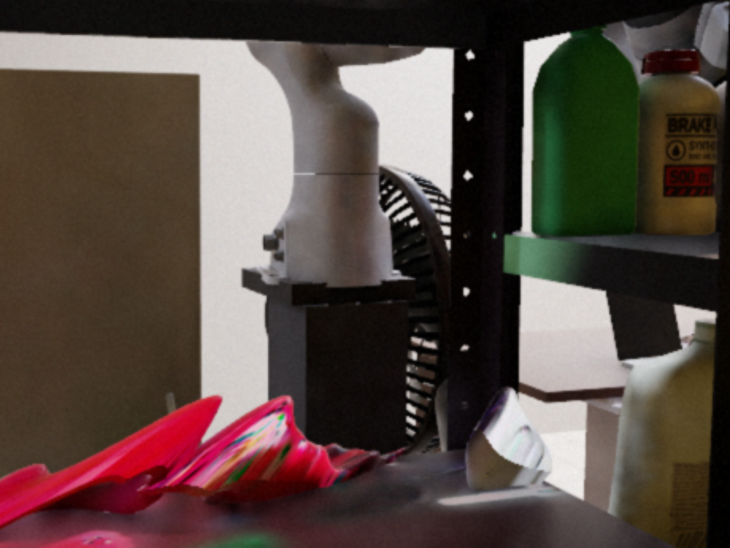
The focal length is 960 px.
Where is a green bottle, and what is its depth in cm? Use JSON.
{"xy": [576, 86], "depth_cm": 76.8}
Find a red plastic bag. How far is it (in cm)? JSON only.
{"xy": [110, 486], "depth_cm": 69.7}
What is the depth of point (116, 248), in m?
1.432
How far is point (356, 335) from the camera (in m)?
1.199
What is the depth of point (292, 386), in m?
1.229
